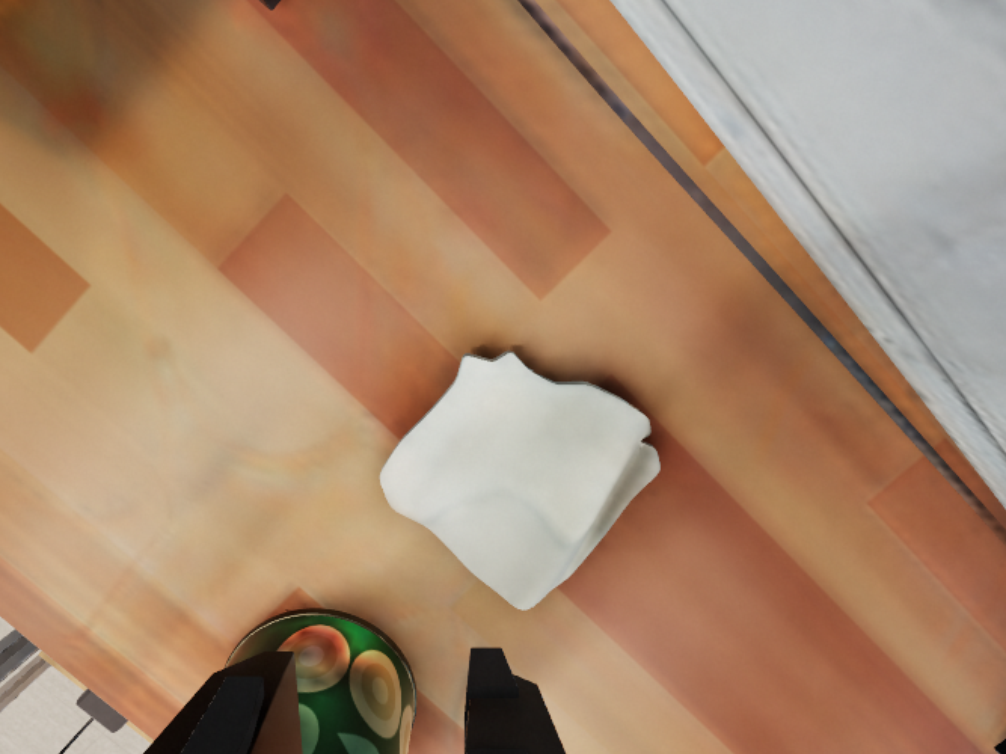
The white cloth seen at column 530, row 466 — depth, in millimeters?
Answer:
137mm
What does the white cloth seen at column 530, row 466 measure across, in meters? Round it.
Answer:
0.07m
